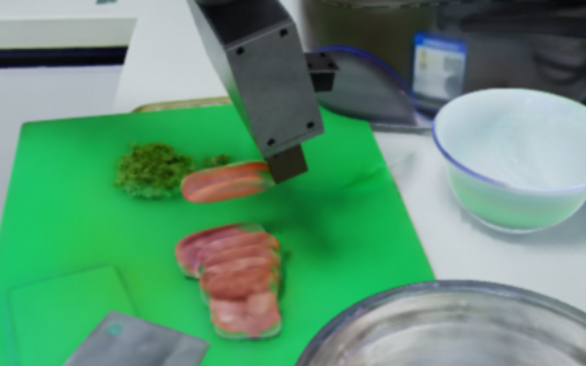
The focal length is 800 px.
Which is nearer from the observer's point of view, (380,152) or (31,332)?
(31,332)

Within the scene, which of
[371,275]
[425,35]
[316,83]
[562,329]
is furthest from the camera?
[425,35]

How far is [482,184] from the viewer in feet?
2.041

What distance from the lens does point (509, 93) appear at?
2.355 feet

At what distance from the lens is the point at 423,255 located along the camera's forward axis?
639mm

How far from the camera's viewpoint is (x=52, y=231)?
661 mm

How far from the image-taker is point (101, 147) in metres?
0.762

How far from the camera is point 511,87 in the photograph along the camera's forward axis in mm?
754

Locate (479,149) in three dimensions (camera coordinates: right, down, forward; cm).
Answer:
(16.7, -2.9, 72.6)

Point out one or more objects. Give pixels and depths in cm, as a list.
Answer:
- meat slice (232, 328): 56.6 cm
- white bowl (503, 132): 72.5 cm

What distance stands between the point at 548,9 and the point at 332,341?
38.9 cm

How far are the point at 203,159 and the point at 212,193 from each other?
155 mm

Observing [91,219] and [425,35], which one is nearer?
[91,219]

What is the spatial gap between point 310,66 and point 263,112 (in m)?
0.083

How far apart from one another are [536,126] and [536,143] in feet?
0.052

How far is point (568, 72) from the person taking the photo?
747mm

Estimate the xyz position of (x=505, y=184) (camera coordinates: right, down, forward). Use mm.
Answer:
(159, 1, 605)

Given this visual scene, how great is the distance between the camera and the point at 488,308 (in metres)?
0.505
